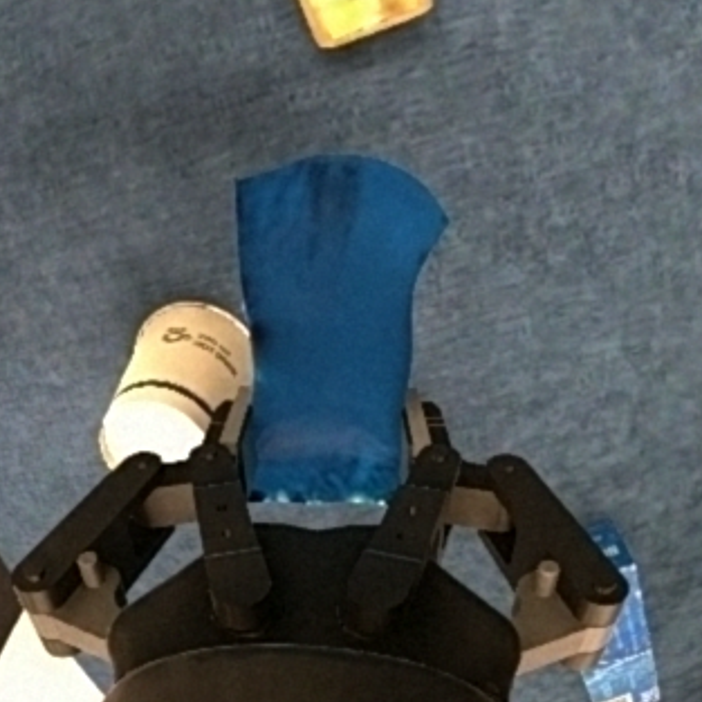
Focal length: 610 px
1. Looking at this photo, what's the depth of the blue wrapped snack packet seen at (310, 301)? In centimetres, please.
17.3
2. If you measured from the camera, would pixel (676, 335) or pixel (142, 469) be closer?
pixel (142, 469)
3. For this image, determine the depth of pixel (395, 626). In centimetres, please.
11.0
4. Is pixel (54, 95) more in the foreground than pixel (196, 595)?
No.
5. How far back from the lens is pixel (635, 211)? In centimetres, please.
29.2
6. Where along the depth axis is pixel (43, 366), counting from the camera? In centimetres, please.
33.5
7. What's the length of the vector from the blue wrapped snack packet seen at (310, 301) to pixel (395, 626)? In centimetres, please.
9.5
